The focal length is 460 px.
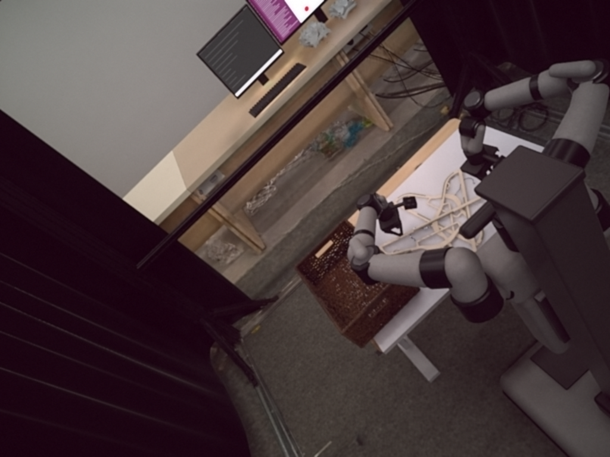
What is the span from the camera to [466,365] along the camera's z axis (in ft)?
6.236

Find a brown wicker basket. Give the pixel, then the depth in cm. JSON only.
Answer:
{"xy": [357, 333], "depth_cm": 141.7}

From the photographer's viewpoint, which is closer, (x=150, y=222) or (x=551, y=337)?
(x=551, y=337)

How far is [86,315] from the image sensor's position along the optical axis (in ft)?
7.429

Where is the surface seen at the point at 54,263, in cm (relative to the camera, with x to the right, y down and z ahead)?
(-124.0, 17.3, 229.3)

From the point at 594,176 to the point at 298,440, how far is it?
179.6 cm

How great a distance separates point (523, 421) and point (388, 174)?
1646mm

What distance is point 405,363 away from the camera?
6.791 feet

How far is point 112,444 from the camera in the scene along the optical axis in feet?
5.578

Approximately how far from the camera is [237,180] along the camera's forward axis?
2.354 metres

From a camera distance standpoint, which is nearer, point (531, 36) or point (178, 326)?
point (531, 36)

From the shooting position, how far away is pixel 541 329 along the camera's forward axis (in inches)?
43.61

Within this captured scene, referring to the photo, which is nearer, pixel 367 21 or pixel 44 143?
pixel 44 143

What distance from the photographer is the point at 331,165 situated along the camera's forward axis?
131.98 inches

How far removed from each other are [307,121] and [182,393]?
5.928ft

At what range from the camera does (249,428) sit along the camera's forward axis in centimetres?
239.7

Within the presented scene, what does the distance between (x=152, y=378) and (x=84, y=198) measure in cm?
91.4

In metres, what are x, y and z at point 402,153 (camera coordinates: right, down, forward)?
(0.619, -0.479, 2.944)
